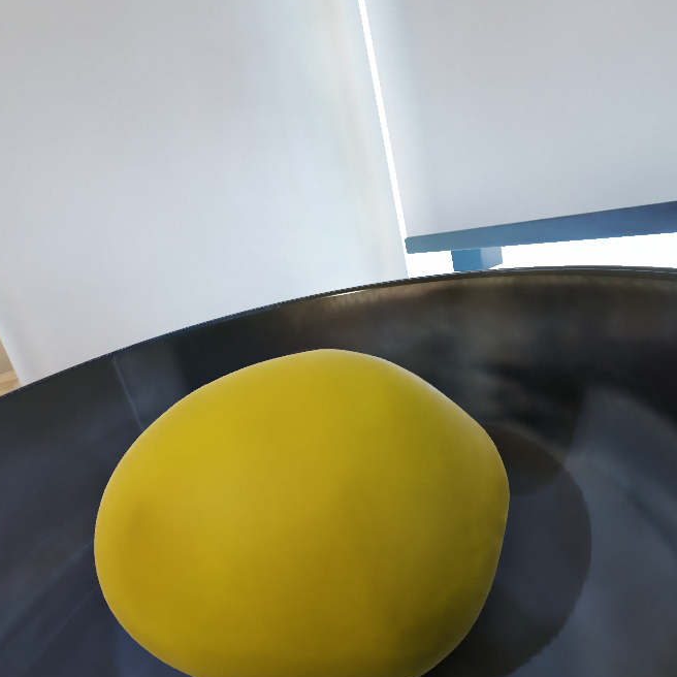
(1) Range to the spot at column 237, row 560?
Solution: 0.057 meters
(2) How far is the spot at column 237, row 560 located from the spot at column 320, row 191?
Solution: 0.406 meters
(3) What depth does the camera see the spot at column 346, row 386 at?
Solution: 0.072 meters
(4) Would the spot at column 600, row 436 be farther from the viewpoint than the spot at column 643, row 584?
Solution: Yes
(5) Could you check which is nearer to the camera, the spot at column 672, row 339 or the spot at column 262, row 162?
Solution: The spot at column 672, row 339
